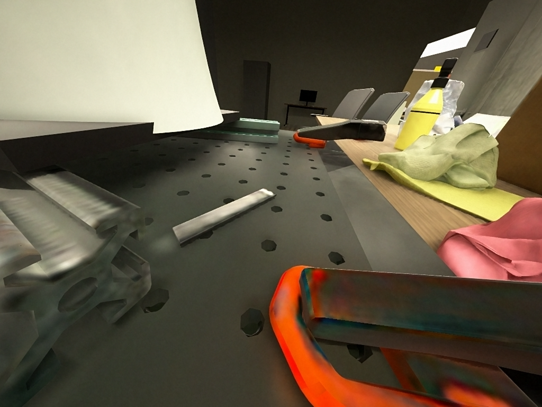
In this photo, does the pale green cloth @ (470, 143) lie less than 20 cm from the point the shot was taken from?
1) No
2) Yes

1

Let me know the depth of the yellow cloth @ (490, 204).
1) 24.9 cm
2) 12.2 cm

1

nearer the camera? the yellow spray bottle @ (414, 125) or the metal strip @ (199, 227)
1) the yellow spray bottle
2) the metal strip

2

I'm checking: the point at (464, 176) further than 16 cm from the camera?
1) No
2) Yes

2

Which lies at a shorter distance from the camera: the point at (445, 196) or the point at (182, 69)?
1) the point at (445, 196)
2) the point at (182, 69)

2

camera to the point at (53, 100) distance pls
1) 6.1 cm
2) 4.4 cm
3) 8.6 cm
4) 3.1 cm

1

